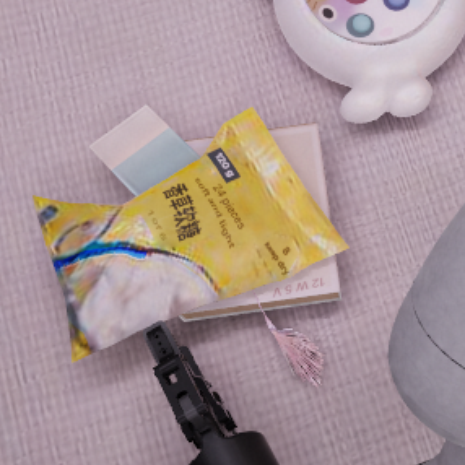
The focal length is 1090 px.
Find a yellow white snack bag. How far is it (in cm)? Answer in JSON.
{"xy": [137, 272], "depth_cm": 98.6}
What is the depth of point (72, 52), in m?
1.13
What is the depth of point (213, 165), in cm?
103.0
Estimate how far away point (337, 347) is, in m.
1.04
